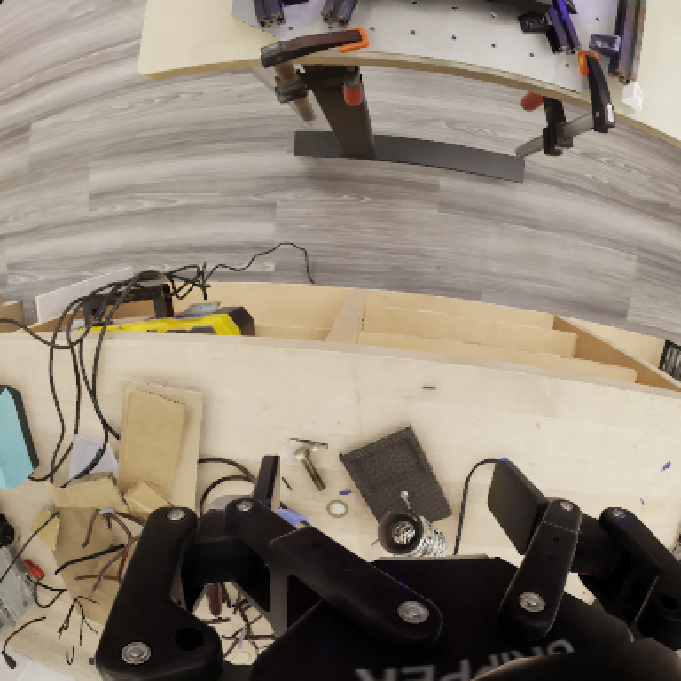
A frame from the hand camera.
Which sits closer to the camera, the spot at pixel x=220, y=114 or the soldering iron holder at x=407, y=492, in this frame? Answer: The soldering iron holder at x=407, y=492
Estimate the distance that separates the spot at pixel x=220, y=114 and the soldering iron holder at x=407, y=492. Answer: Roughly 51 in
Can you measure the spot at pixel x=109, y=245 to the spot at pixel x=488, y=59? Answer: Roughly 56 in
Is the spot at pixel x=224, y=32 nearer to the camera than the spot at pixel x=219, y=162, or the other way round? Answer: The spot at pixel x=224, y=32
